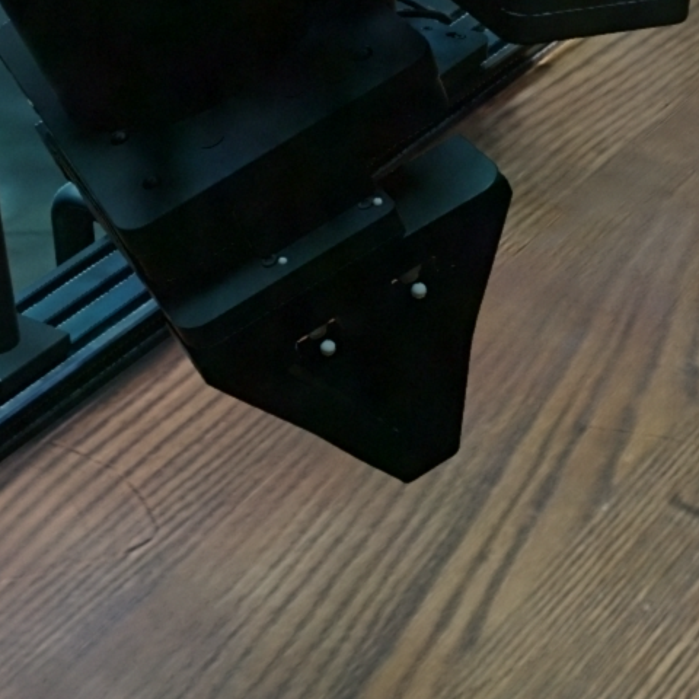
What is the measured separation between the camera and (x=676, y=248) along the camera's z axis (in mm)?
839

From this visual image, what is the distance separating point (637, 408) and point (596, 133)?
0.241 m

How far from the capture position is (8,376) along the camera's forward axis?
0.706 metres

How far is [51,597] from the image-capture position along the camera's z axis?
0.638 meters

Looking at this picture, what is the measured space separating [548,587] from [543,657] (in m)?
0.036

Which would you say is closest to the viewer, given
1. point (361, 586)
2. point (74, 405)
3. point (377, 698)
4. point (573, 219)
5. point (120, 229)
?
point (120, 229)

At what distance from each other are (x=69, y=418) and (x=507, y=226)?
24.2cm

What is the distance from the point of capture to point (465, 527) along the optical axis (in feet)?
2.202

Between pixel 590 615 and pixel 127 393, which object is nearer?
pixel 590 615

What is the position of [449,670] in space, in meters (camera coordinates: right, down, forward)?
(0.034, 0.108, 0.608)

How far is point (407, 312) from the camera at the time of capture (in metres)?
0.369

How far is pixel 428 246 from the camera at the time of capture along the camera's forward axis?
342mm

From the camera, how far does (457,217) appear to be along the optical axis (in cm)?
34.1

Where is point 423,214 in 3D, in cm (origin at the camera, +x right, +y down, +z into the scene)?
(1.4, -2.5, 34.0)

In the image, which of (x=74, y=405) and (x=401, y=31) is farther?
(x=74, y=405)

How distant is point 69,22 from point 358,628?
339 mm

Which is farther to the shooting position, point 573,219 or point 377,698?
point 573,219

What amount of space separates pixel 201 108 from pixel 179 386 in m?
0.415

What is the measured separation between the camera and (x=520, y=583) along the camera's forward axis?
645mm

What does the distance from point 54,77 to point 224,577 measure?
0.330 meters

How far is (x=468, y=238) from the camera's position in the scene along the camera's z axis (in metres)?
0.347

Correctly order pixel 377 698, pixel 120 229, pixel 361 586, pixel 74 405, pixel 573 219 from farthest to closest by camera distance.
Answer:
pixel 573 219 → pixel 74 405 → pixel 361 586 → pixel 377 698 → pixel 120 229

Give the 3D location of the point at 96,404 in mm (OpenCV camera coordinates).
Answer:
(-103, 22, 738)
